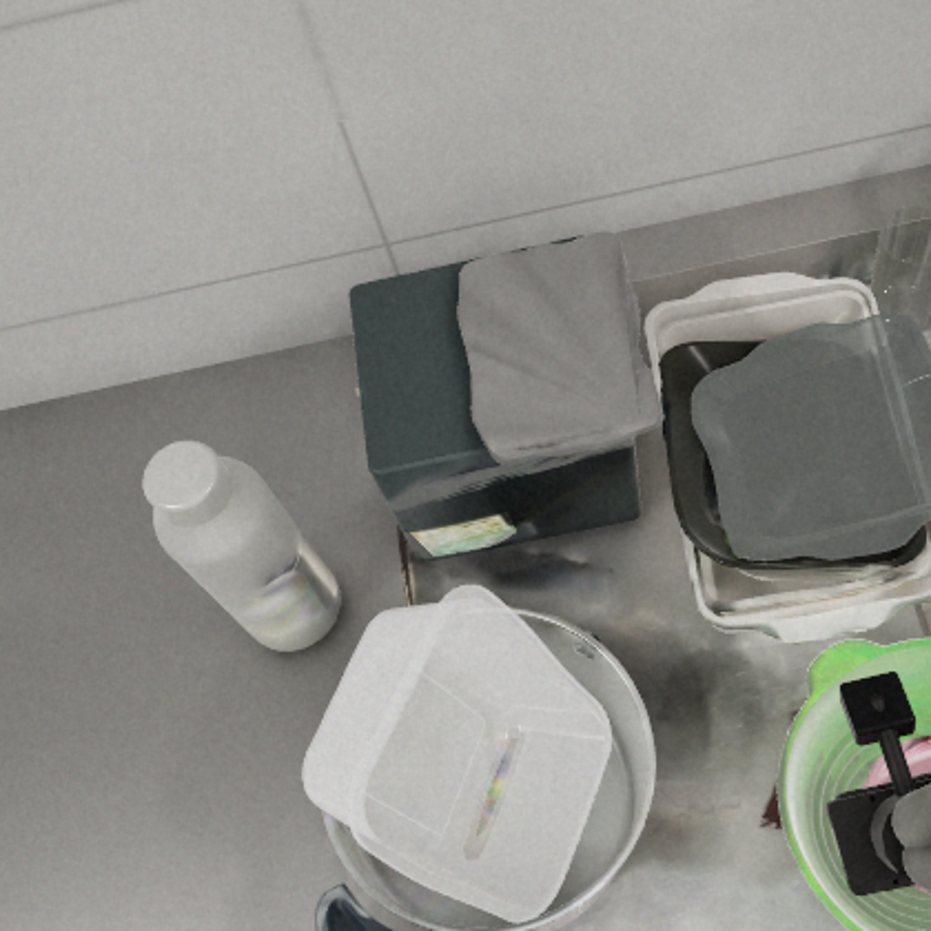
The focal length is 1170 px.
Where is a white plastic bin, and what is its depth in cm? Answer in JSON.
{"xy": [446, 710], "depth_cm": 98.3}
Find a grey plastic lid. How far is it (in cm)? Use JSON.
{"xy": [852, 408], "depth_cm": 103.3}
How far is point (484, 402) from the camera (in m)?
0.957
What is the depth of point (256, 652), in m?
1.100
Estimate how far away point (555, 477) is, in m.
1.012
